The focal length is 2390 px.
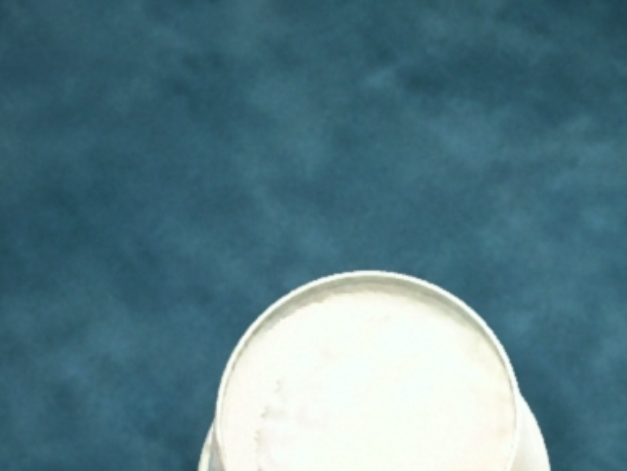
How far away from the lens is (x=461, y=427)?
16.77 inches

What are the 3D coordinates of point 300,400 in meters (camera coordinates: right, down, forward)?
(-0.002, 0.029, 0.428)

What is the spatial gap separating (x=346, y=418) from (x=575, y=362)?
0.102m

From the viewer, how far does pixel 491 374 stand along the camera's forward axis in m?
0.428

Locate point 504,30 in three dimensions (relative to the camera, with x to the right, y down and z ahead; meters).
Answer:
(0.043, -0.046, 0.536)

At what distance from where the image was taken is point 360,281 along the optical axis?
433 millimetres

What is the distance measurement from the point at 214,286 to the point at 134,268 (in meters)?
0.018

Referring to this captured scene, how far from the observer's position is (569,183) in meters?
0.526

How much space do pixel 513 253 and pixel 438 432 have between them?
104 millimetres

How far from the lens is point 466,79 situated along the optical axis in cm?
53.4

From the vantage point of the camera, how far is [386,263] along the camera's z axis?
52.3cm

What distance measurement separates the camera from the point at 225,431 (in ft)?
1.402

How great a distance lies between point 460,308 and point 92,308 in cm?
12.0

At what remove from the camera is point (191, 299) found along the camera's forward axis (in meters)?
0.522

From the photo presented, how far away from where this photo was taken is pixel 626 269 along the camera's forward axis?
52.1 centimetres

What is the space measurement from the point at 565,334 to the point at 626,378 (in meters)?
0.016

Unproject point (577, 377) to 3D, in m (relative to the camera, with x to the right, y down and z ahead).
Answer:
(0.057, 0.031, 0.515)
